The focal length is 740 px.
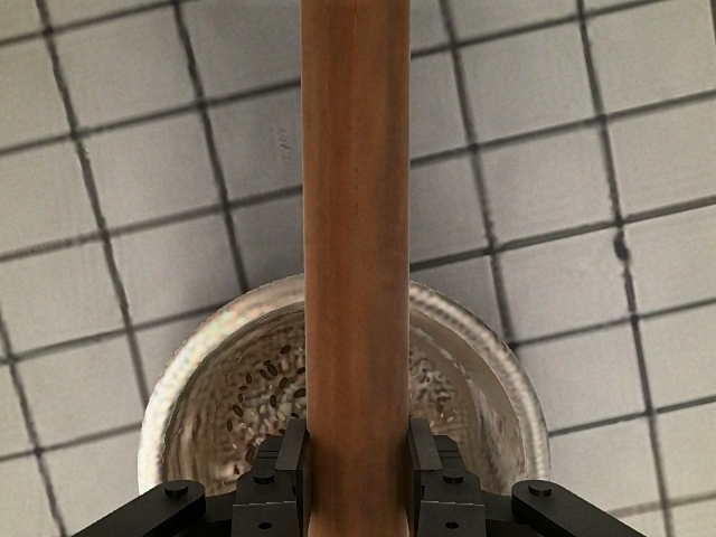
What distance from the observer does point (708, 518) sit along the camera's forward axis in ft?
0.993

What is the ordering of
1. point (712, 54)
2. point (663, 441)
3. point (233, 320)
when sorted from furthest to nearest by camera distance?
point (663, 441) → point (712, 54) → point (233, 320)

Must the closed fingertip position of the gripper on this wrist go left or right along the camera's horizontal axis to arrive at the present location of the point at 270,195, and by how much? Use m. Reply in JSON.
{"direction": "left", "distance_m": 0.034}

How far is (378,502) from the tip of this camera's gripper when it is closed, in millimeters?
16

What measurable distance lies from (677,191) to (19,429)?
0.903 feet

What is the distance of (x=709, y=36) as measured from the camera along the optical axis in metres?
0.275

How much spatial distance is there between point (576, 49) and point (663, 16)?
0.034m

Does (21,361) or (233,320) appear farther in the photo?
(21,361)

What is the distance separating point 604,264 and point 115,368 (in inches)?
7.73

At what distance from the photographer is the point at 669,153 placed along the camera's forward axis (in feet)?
0.923

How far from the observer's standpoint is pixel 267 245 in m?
0.286

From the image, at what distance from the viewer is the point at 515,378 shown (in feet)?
0.795

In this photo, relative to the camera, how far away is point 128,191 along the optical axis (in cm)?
28.3

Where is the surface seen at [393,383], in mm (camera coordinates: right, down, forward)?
(9, 29, 187)

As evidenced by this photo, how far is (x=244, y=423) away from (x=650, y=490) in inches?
6.56

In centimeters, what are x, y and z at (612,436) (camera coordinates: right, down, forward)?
(10.2, 6.8, 29.8)

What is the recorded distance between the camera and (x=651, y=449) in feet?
0.979

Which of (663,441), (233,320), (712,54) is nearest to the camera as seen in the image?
(233,320)

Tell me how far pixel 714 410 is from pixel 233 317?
0.196m

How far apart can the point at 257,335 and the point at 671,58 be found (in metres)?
0.186

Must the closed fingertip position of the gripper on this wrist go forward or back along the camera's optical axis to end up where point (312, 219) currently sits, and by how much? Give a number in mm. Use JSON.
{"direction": "back", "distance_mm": 20}

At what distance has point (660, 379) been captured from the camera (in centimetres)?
29.4

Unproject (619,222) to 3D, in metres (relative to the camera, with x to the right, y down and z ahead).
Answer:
(0.101, -0.018, 0.285)

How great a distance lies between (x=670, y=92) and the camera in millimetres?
278

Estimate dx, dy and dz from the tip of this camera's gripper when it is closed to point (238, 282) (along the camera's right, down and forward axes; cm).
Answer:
(-4.7, -4.7, 8.6)

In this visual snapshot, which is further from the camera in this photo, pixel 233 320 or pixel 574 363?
pixel 574 363

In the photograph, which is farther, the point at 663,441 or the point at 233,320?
the point at 663,441
